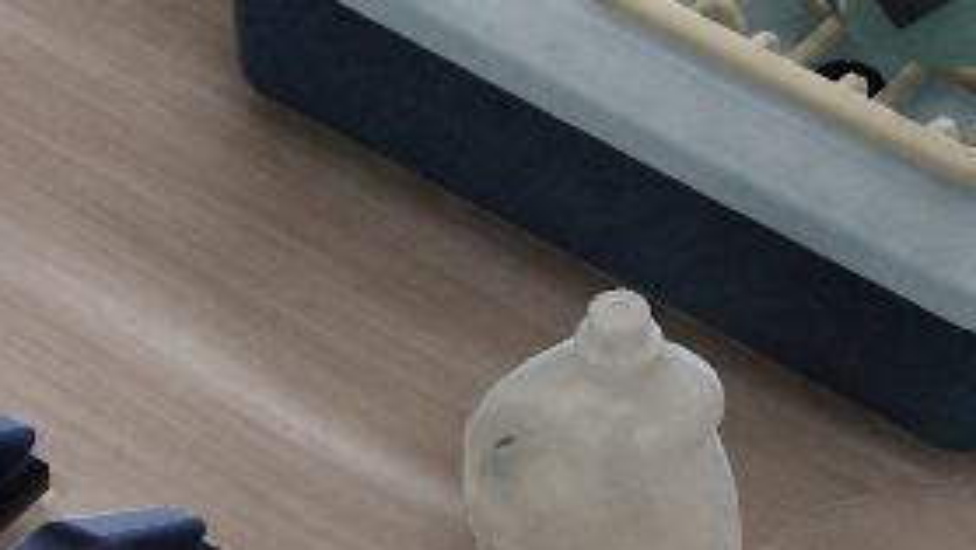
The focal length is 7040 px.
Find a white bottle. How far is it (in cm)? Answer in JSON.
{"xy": [638, 544], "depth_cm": 159.8}
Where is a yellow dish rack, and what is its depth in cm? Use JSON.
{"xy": [694, 22], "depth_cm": 164.3}
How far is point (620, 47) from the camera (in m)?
1.65
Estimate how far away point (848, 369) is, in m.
1.66
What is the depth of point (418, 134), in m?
1.73
